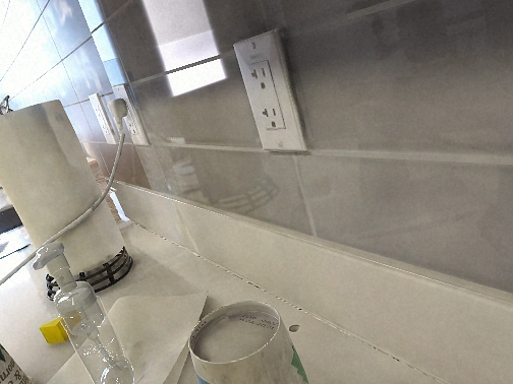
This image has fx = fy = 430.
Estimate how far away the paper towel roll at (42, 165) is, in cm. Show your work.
True span ≈ 19.4 cm
Edges: (12, 111), (73, 221)
Span in the image = √((73 - 12)² + (221 - 111)²) = 126 px
Depth = focal length × true span / span in the image = 430 × 19.4 / 126 = 66.2 cm
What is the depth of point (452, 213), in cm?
31.7
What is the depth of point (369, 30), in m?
0.306
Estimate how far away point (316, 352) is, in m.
0.466
